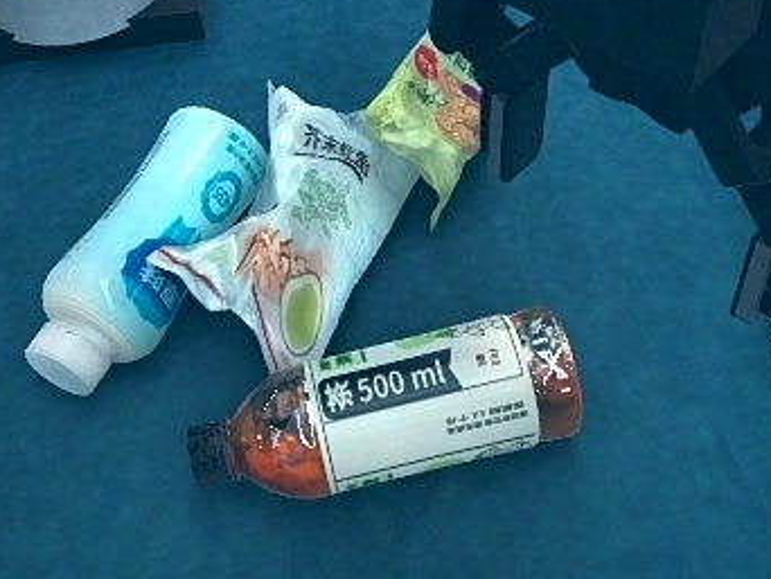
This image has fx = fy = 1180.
**Question:** How wide is the tea drink bottle at (x=488, y=408), so I know how far to open the claw (centimeters)? A rough figure will do.
**Answer:** 6cm

**Question:** If I'm looking through this camera, how far away is the tea drink bottle at (x=488, y=408) (centimeters)? A rough figure will do.
**Answer:** 56cm

**Question:** How long is the tea drink bottle at (x=488, y=408) physically (centimeters)? A rough figure will do.
**Answer:** 17cm

**Question:** Estimate the real-world distance between the white snack bag at (x=332, y=221) and the tea drink bottle at (x=488, y=408). Use centimeters. A rough figure will do.
**Answer:** 15cm

